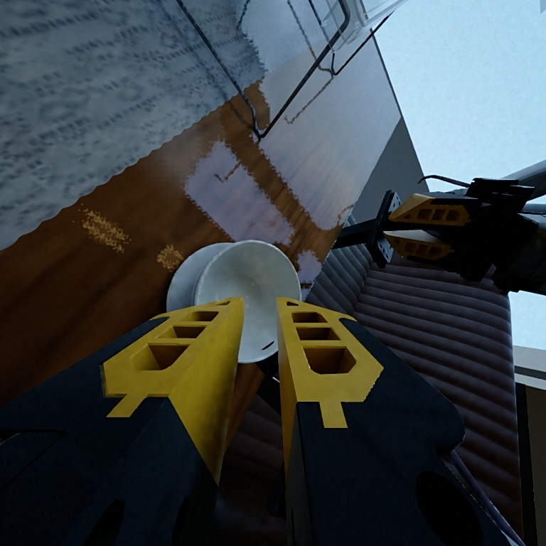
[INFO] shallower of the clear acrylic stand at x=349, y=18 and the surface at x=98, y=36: the clear acrylic stand at x=349, y=18
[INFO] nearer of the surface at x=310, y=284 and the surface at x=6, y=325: the surface at x=6, y=325
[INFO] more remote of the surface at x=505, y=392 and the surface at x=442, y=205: the surface at x=505, y=392
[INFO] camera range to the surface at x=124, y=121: 16.9 centimeters
